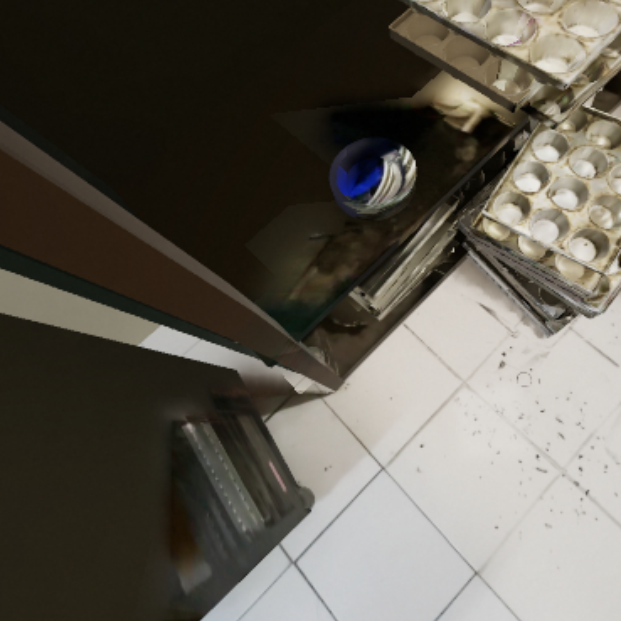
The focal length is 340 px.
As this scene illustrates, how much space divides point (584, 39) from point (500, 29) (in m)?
0.12

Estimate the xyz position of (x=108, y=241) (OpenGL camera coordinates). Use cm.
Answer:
(-10.0, 3.8, -21.6)

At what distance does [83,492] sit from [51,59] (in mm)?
549

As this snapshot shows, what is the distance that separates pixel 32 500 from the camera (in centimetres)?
36.5

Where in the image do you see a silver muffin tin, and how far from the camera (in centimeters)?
(554, 194), 61.8 centimeters

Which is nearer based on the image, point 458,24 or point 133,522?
point 133,522

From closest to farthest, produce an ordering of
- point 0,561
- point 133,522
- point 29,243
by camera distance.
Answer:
point 29,243
point 0,561
point 133,522

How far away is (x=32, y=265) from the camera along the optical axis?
259 mm

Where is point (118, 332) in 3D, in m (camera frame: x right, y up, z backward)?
(-0.470, -0.061, -1.061)

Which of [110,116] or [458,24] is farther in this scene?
[110,116]

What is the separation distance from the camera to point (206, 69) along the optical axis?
0.65 meters

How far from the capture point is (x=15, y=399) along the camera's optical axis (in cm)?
41.8

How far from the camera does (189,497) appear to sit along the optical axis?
52.1 centimetres

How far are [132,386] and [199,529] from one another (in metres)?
0.23

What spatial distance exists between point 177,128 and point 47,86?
0.599 feet

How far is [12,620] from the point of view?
299mm

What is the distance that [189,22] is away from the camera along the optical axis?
0.59 metres

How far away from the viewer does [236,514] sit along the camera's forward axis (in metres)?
0.58
